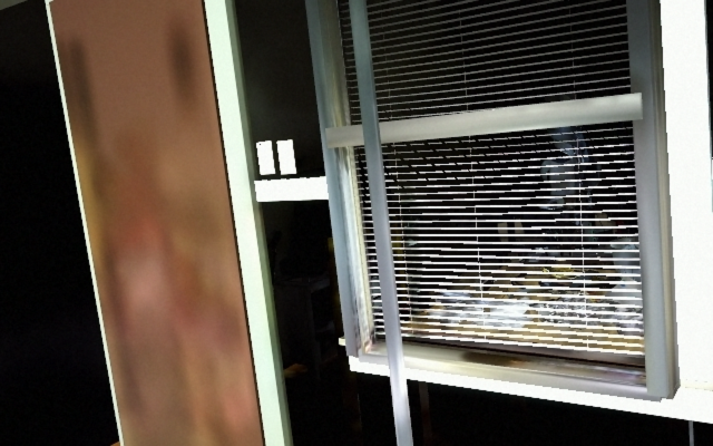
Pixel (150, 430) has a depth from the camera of 3.1 meters.
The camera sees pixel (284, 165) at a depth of 2.4 meters.
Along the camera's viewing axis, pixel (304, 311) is 3.9 meters out.
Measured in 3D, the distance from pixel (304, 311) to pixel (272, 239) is 0.5 meters.
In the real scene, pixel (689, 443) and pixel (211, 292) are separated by 1.7 meters, point to point.
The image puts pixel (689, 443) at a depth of 1.8 meters.
